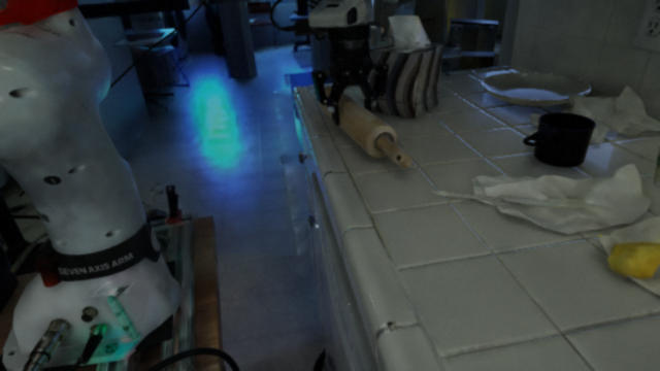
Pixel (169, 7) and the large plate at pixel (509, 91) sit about 84.7 cm from each other.
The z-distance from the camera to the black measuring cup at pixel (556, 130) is 57.4 cm.
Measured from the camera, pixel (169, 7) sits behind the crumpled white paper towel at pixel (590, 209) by 50.9 cm.
